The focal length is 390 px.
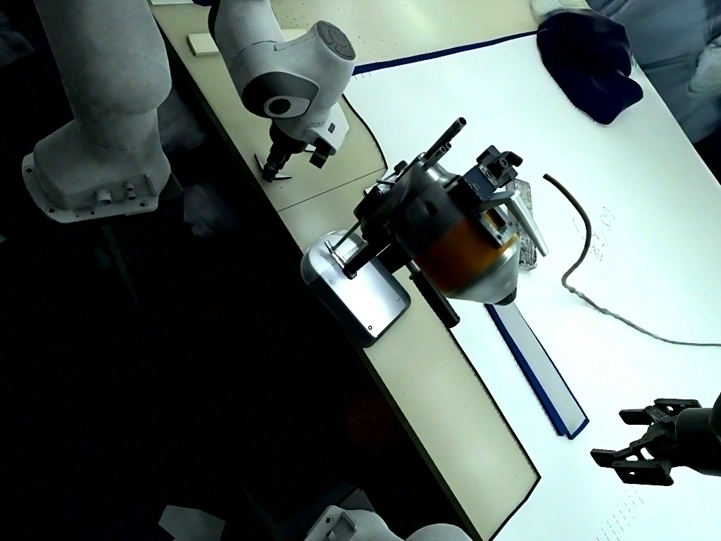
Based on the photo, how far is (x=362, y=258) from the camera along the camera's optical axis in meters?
0.76

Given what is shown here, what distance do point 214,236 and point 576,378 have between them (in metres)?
1.07

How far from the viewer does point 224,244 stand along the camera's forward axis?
46.70 inches

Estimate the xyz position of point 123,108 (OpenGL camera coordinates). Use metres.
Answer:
(-0.258, 0.176, -0.429)

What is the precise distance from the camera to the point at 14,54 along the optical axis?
4.900 ft

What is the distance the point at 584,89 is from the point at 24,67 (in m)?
2.10

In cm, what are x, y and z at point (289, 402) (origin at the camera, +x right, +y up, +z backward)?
(-27.1, -50.0, -149.4)

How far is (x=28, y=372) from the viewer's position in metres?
1.22

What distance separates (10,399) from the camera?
3.883 feet

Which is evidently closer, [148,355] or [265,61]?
[265,61]

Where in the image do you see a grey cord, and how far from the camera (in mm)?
(550, 179), 503 mm

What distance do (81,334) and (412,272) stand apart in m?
1.21

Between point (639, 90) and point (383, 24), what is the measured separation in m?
1.01

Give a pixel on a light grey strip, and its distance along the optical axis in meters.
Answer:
[508, 317], 0.966 meters

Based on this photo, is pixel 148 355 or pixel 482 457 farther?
pixel 148 355

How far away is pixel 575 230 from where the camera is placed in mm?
1200

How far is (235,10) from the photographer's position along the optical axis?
0.54 meters

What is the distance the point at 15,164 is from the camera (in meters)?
1.39

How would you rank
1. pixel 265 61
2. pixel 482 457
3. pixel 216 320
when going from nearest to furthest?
pixel 265 61, pixel 482 457, pixel 216 320
